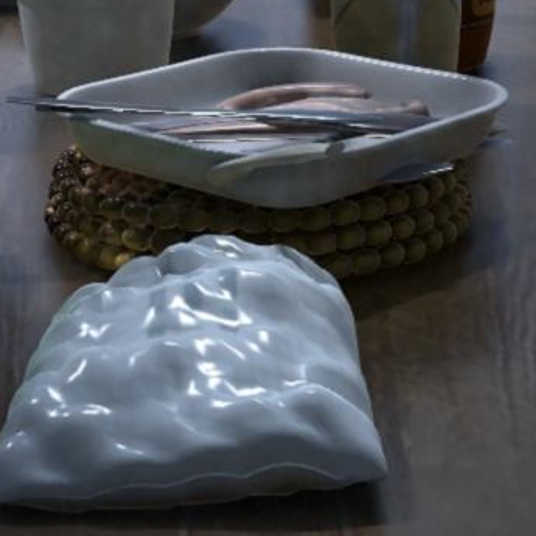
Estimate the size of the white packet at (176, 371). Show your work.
True size ≈ 9.9 cm
Edges: (18, 389), (358, 352)
Size in the image = √((358 - 18)² + (389 - 352)²) = 342 px
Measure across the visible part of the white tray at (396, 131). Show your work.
True size ≈ 17.5 cm
Edges: (68, 128), (508, 128)
Size in the image = 508 - 68 = 440 px
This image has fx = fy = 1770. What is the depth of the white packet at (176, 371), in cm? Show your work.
Depth = focal length × true size / size in the image = 1770 × 9.9 / 342 = 51.2 cm
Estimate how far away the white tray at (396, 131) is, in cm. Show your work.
Depth = focal length × true size / size in the image = 1770 × 17.5 / 440 = 70.4 cm
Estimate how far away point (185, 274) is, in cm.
54.2
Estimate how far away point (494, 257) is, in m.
0.667
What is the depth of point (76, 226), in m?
0.664
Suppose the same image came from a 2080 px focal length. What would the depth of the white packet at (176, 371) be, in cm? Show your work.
Depth = focal length × true size / size in the image = 2080 × 9.9 / 342 = 60.2 cm
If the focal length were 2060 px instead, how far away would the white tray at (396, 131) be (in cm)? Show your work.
Depth = focal length × true size / size in the image = 2060 × 17.5 / 440 = 81.9 cm
